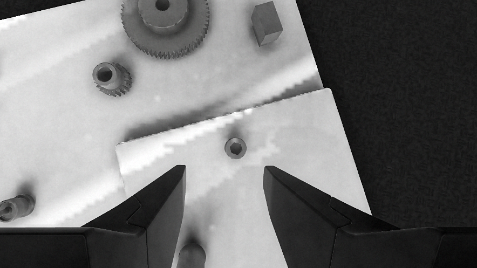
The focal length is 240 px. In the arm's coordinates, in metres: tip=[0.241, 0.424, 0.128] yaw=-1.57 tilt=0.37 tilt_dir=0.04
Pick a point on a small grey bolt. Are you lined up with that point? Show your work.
Small grey bolt: pixel (233, 149)
Going straight down, the gripper lands at: (219, 165)
Error right in the image ~ 0.008 m
Error up in the image ~ 0.010 m
Image right, in the arm's axes = (cos(yaw), sin(yaw)) = (cos(-1.57), sin(-1.57)) = (0.001, -1.000)
Image up, in the arm's axes = (-sin(yaw), cos(yaw)) = (1.000, 0.001)
Move = error right * image right + error up * image up = 0.008 * (0.001, -1.000) + 0.010 * (1.000, 0.001) = (0.010, -0.008) m
Target = tip + move = (0.241, 0.424) + (0.010, -0.008) = (0.251, 0.416) m
Distance to move = sqrt(0.010**2 + (-0.008)**2) = 0.013 m
Lined up (within 0.02 m)? 0.013 < 0.02, so yes
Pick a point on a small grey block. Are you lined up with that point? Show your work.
Small grey block: pixel (266, 33)
Going straight down, the gripper lands at: (219, 165)
Error right in the image ~ 0.028 m
Error up in the image ~ 0.084 m
Image right, in the arm's axes = (cos(yaw), sin(yaw)) = (cos(-1.57), sin(-1.57)) = (0.001, -1.000)
Image up, in the arm's axes = (-sin(yaw), cos(yaw)) = (1.000, 0.001)
Move = error right * image right + error up * image up = 0.028 * (0.001, -1.000) + 0.084 * (1.000, 0.001) = (0.084, -0.028) m
Target = tip + move = (0.241, 0.424) + (0.084, -0.028) = (0.325, 0.396) m
Distance to move = sqrt(0.084**2 + (-0.028)**2) = 0.089 m
Lined up (within 0.02 m)? 0.089 >= 0.02, so no
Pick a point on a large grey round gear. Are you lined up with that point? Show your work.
Large grey round gear: pixel (171, 2)
Going straight down, the gripper lands at: (219, 165)
Error right in the image ~ -0.033 m
Error up in the image ~ 0.107 m
Image right, in the arm's axes = (cos(yaw), sin(yaw)) = (cos(-1.57), sin(-1.57)) = (0.001, -1.000)
Image up, in the arm's axes = (-sin(yaw), cos(yaw)) = (1.000, 0.001)
Move = error right * image right + error up * image up = -0.033 * (0.001, -1.000) + 0.107 * (1.000, 0.001) = (0.107, 0.033) m
Target = tip + move = (0.241, 0.424) + (0.107, 0.033) = (0.348, 0.457) m
Distance to move = sqrt(0.107**2 + 0.033**2) = 0.112 m
Lined up (within 0.02 m)? 0.112 >= 0.02, so no
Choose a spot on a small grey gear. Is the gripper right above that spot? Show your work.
Small grey gear: pixel (110, 74)
Going straight down, the gripper lands at: (219, 165)
Error right in the image ~ -0.077 m
Error up in the image ~ 0.061 m
Image right, in the arm's axes = (cos(yaw), sin(yaw)) = (cos(-1.57), sin(-1.57)) = (0.001, -1.000)
Image up, in the arm's axes = (-sin(yaw), cos(yaw)) = (1.000, 0.001)
Move = error right * image right + error up * image up = -0.077 * (0.001, -1.000) + 0.061 * (1.000, 0.001) = (0.061, 0.077) m
Target = tip + move = (0.241, 0.424) + (0.061, 0.077) = (0.302, 0.501) m
Distance to move = sqrt(0.061**2 + 0.077**2) = 0.098 m
Lined up (within 0.02 m)? 0.098 >= 0.02, so no
